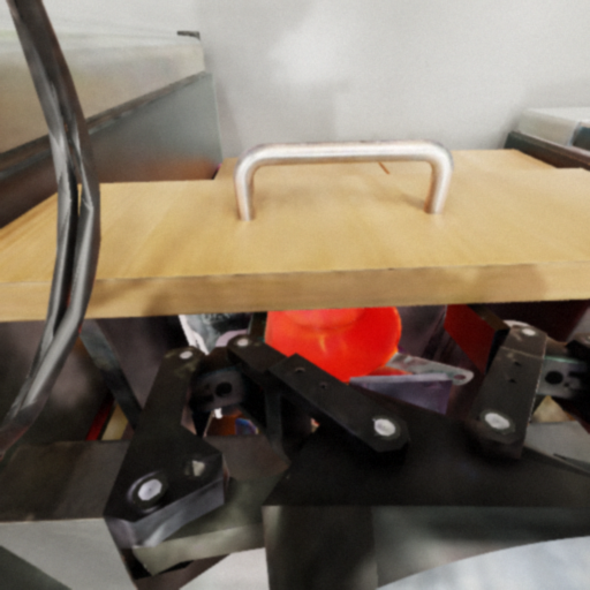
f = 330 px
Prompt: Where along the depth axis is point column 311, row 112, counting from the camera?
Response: 80.9 cm

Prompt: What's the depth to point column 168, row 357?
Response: 10.7 cm

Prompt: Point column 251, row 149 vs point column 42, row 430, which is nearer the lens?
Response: point column 251, row 149

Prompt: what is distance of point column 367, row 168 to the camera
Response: 67.7 cm

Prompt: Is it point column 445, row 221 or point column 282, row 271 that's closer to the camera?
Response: point column 282, row 271

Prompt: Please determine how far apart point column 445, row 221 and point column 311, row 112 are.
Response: 77.1 cm

